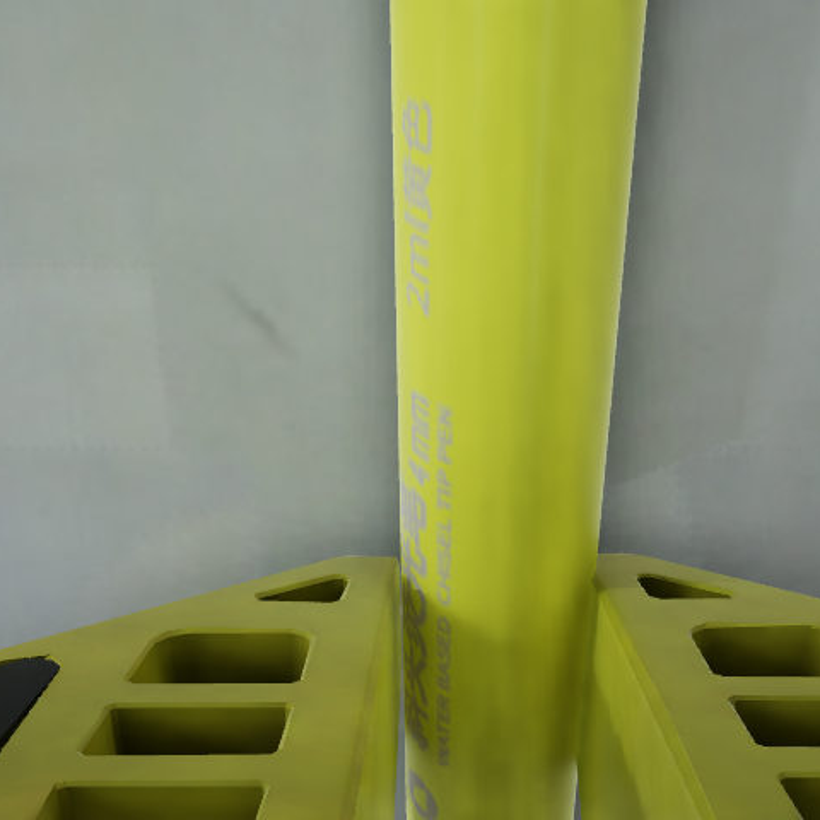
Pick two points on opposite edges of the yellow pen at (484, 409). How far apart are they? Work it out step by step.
Real size ≈ 1.5 cm
Edge pixels: (398, 409), (609, 409)
Size in pixels = 609 - 398 = 211 px
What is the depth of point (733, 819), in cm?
7.0
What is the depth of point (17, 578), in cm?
13.6
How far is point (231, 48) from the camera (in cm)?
10.9
